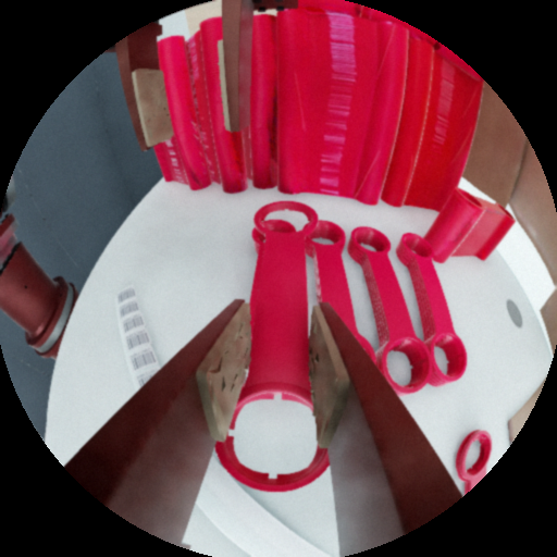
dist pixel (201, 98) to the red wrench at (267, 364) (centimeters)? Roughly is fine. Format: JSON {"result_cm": 31}
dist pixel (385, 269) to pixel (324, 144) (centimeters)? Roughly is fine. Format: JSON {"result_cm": 17}
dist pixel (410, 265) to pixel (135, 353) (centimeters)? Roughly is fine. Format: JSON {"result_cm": 25}
